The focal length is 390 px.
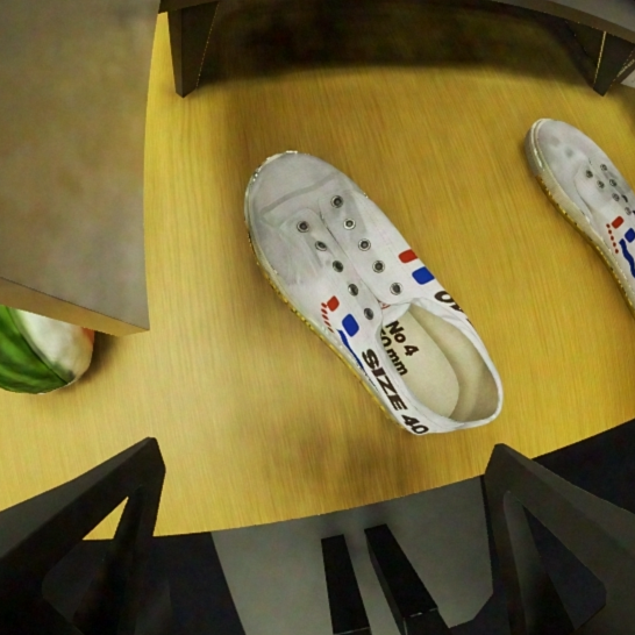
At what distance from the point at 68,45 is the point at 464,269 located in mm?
307

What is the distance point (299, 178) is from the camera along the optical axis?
0.884 ft

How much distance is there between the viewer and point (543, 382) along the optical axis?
11.77 inches

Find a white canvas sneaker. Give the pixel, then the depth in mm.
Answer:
[415, 350], 277 mm

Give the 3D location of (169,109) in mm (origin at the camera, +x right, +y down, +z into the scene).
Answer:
(-145, -207, 330)

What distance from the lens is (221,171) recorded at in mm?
319

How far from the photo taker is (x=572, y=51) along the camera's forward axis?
1.242 feet

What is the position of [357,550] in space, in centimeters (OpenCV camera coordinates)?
(8.4, 49.5, 72.5)

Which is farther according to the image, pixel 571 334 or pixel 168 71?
pixel 168 71

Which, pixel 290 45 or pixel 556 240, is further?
pixel 290 45

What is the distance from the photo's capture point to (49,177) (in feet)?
0.283

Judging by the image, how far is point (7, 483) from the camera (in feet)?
0.869

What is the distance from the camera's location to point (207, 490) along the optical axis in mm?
275

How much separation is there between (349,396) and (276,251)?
4.73 inches

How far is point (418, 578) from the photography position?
48.2 cm

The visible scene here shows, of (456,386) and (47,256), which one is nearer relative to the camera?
(47,256)

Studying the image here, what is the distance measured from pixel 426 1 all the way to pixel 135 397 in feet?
1.819

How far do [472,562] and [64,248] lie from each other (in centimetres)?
95.9
